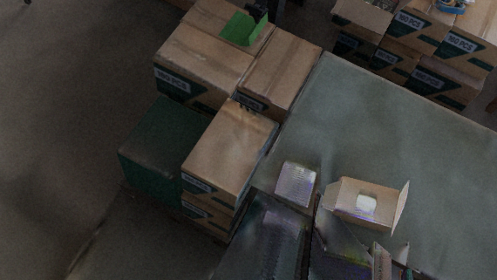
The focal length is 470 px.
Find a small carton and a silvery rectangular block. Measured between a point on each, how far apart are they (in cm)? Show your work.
Small carton: at (366, 203), depth ≈ 199.7 cm
Silvery rectangular block: at (295, 189), depth ≈ 204.3 cm
Offset in the image plane ≈ 30.9 cm
Depth offset = 204.3 - 199.7 = 4.6 cm
Straight-line distance = √(offset in the image plane² + depth offset²) = √(30.9² + 4.6²) = 31.2 cm
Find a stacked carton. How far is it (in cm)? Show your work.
Pixel: (248, 138)
Opposite edges: (202, 200), (252, 109)
Span in pixels = √((252 - 202)² + (200 - 109)²) = 104 px
Actual span ≈ 49.5 cm
Depth = focal length · actual span / span in pixels = 470 · 49.5 / 104 = 223.7 cm
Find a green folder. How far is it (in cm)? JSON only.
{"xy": [235, 28], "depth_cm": 247.6}
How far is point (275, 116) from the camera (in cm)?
235.8
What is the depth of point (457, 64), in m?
2.98
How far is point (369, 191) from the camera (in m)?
2.03
